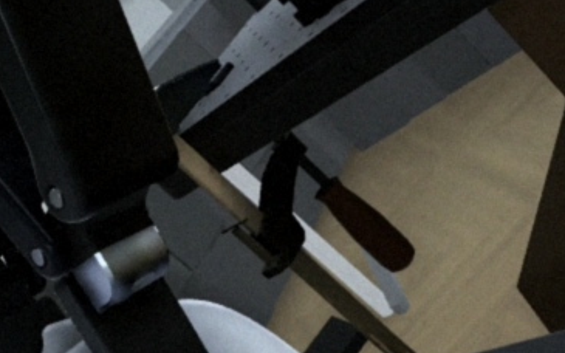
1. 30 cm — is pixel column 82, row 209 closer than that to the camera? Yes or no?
yes
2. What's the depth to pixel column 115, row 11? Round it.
19 cm
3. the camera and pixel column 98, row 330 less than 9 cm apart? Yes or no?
no
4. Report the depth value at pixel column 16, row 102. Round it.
18 cm
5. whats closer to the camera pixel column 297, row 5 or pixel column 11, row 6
pixel column 11, row 6
